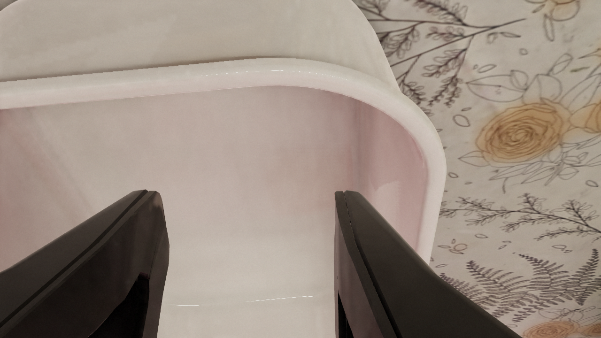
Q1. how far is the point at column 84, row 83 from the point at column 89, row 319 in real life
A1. It's about 77 millimeters.

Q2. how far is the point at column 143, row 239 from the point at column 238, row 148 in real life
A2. It's about 160 millimeters.

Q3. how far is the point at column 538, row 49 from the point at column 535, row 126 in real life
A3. It's about 44 millimeters.

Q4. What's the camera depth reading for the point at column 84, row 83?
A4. Depth: 125 millimeters.

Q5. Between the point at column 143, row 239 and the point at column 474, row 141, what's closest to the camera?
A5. That's the point at column 143, row 239.

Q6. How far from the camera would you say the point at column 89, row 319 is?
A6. It's roughly 62 millimeters from the lens.

